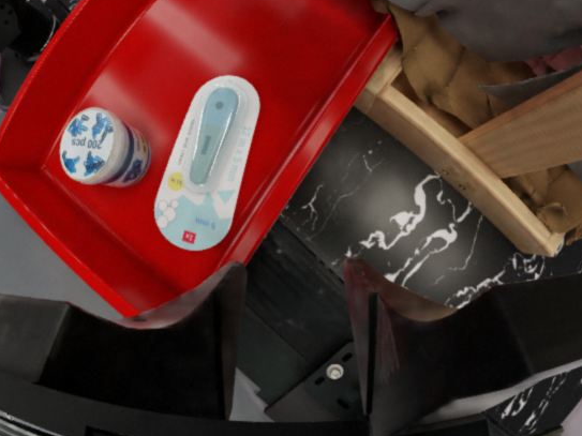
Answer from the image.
> What depth does the camera see the spot at (170, 243) at (cm)? Answer in a sentence.
The distance between the lens and the spot at (170, 243) is 30.9 centimeters.
> What depth does the camera see the spot at (112, 302) at (cm)? Answer in a sentence.
The distance between the lens and the spot at (112, 302) is 23.4 centimeters.
> What depth does the camera see the spot at (151, 201) at (cm)? Answer in a sentence.
The distance between the lens and the spot at (151, 201) is 31.1 centimeters.
